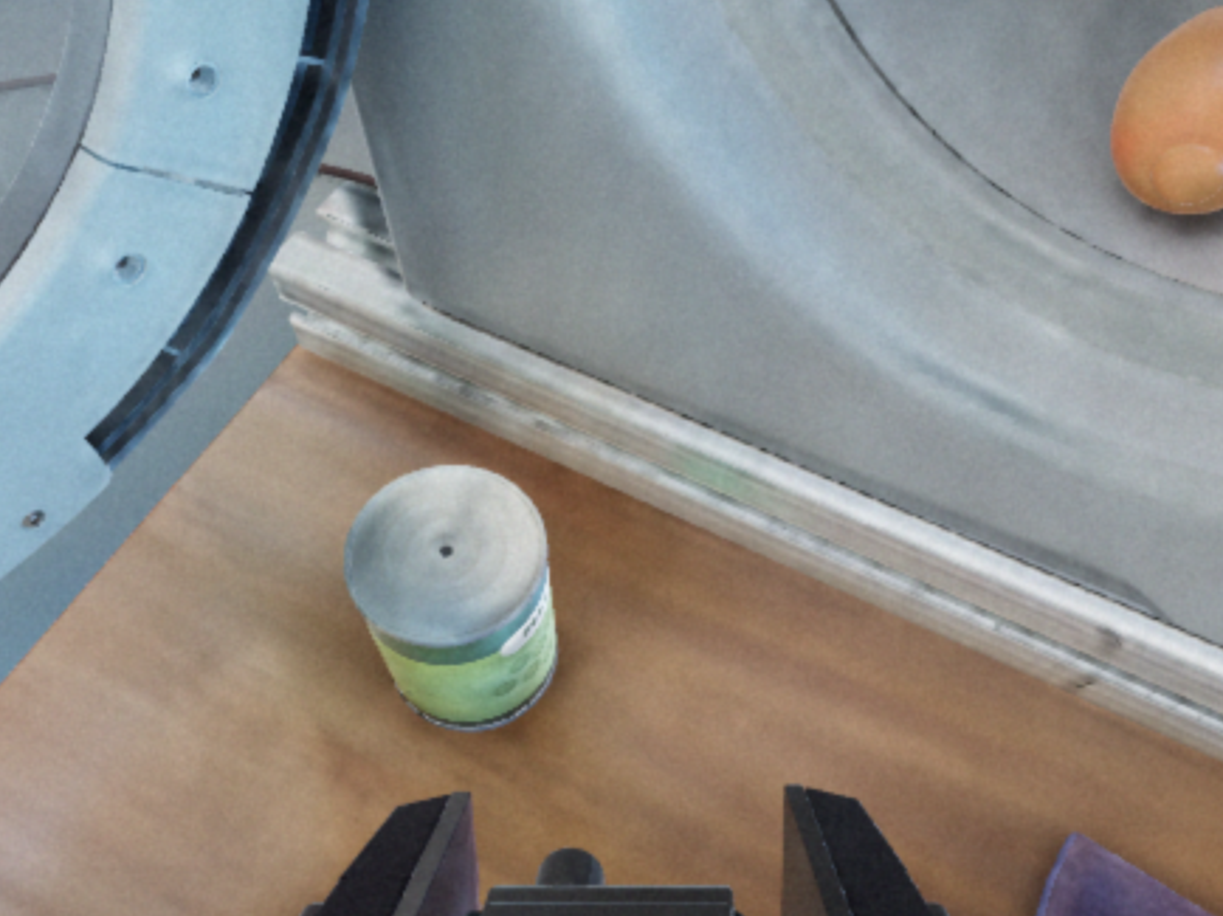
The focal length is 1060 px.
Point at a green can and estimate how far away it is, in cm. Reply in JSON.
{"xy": [480, 658], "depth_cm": 22.9}
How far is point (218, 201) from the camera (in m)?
0.169
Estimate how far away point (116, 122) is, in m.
0.147
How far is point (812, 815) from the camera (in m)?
0.165
